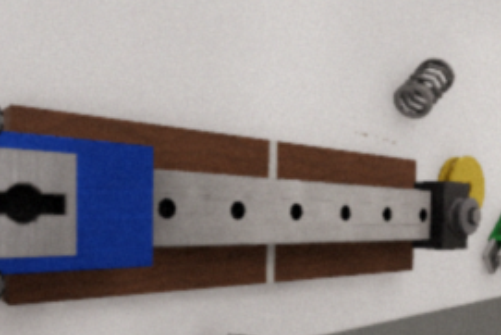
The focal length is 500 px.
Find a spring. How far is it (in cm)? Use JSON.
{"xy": [448, 71], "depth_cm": 38.0}
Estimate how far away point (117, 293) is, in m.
0.24
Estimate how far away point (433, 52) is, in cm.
41.7
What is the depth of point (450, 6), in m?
0.43
